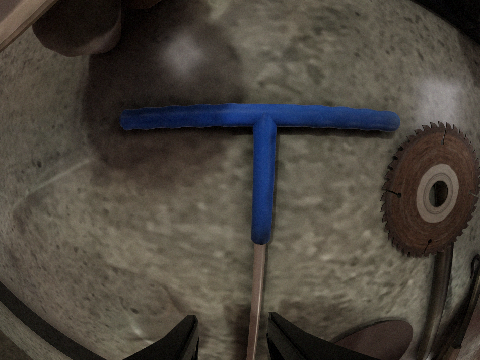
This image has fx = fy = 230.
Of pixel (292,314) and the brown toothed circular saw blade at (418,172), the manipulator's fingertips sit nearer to pixel (292,314).
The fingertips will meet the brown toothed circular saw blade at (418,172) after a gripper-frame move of 0.130 m right, 0.077 m up and 0.022 m forward.
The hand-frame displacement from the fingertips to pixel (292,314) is 0.047 m right, 0.029 m down and 0.042 m forward.
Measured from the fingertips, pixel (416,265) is 0.158 m away.
